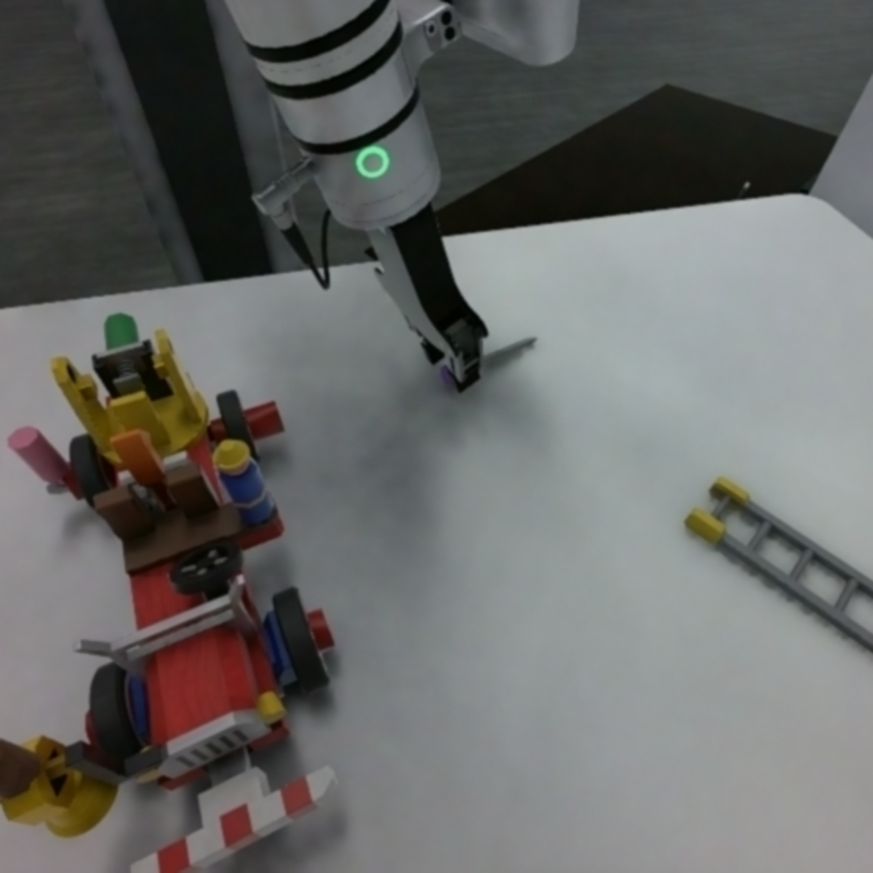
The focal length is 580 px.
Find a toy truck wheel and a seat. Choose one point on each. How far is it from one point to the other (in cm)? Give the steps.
Toy truck wheel: at (294, 632), depth ≈ 24.9 cm
Seat: at (138, 531), depth ≈ 27.2 cm
Offset in the image plane ≈ 8.8 cm
Depth offset = 27.2 - 24.9 = 2.3 cm
Straight-line distance = sqrt(offset in the image plane^2 + depth offset^2) = sqrt(8.8^2 + 2.3^2) = 9.1 cm
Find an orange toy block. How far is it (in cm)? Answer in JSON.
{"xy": [149, 461], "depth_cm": 26.0}
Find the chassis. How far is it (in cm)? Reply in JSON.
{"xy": [224, 708], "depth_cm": 21.0}
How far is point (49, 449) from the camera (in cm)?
30.1
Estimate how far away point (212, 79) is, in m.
0.603
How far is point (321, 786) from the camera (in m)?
0.215
